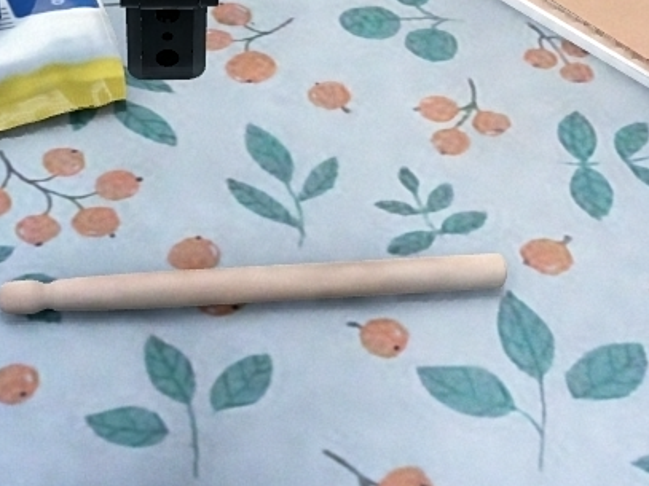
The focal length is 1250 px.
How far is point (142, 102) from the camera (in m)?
0.674
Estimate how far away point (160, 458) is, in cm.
51.6
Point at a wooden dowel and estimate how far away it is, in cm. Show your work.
Location: (442, 279)
Endpoints: (250, 266), (252, 302)
Size in the image = sqrt((252 - 250)^2 + (302 - 266)^2) = 36 px
Physical size ≈ 1.7 cm
Depth = focal length * physical size / size in the image = 1250 * 1.7 / 36 = 59.0 cm
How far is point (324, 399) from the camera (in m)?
0.546
